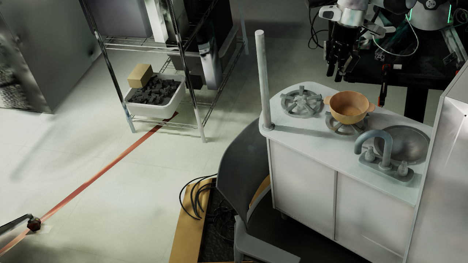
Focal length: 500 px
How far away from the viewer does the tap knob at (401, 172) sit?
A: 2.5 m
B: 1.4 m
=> B
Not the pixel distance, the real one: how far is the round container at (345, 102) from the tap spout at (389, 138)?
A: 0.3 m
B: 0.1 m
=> A
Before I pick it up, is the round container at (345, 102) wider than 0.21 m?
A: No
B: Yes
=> A
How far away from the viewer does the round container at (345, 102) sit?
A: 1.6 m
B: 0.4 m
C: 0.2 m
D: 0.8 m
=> A
